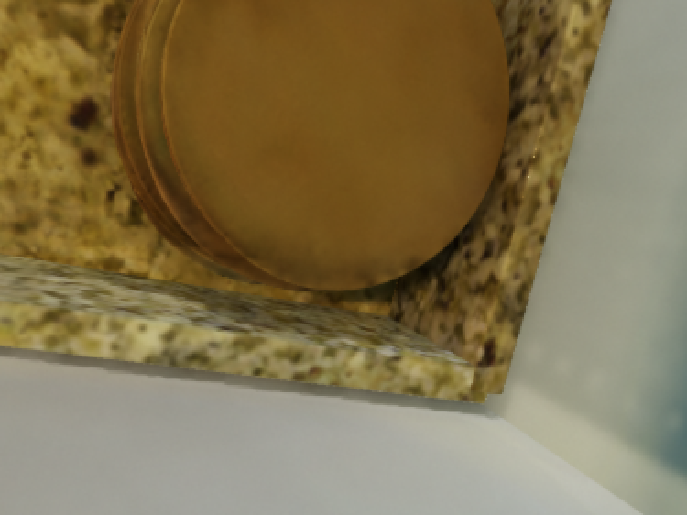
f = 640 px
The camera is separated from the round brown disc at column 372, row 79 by 0.302 m.
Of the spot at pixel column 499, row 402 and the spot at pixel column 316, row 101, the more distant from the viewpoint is the spot at pixel column 499, row 402.
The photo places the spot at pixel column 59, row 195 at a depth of 0.331 m.
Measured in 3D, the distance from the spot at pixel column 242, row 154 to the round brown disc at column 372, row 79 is 0.071 m.
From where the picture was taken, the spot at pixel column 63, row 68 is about 0.321 m away.
